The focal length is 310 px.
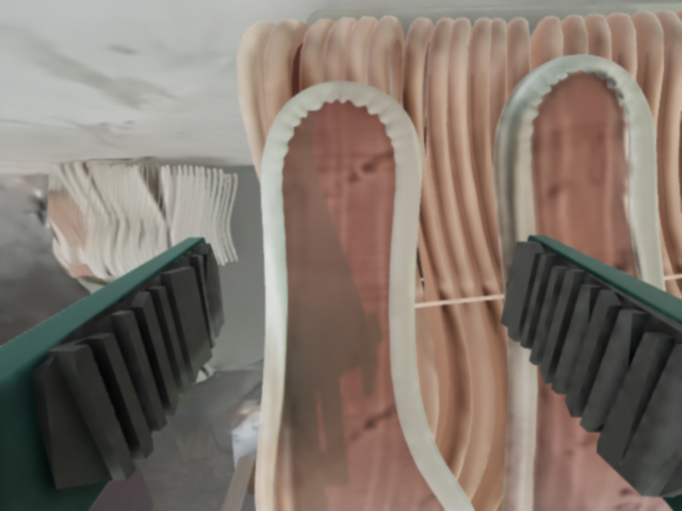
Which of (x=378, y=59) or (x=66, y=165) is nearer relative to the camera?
(x=378, y=59)

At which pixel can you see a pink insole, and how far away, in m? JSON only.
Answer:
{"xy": [358, 449], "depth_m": 0.104}

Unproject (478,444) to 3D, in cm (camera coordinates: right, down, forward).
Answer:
(5.2, 7.2, 11.9)

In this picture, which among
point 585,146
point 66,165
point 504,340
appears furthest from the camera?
point 66,165

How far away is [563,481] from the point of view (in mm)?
107

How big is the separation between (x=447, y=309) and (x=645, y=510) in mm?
93

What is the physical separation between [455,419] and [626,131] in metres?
0.119

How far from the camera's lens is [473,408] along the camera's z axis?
12.5 cm

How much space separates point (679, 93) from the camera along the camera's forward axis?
118 mm

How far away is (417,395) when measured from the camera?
10.5 centimetres

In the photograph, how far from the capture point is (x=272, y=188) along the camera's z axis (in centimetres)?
10.7

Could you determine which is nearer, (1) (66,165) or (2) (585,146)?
(2) (585,146)

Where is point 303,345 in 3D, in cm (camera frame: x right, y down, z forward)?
(-1.3, 3.1, 10.7)

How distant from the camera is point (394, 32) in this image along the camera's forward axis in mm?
119

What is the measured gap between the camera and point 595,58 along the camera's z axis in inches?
4.15

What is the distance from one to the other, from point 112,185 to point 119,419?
31.21 inches

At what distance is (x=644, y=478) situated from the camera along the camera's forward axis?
4.1 centimetres

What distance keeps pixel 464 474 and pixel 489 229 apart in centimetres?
9.7
